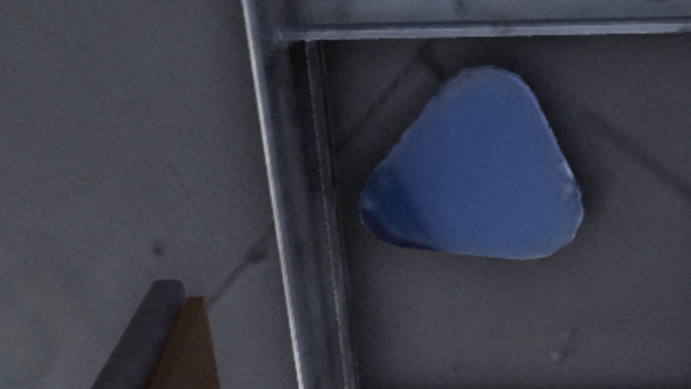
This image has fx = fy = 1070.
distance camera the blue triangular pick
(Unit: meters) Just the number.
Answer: 0.146
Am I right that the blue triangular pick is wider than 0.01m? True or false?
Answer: True.
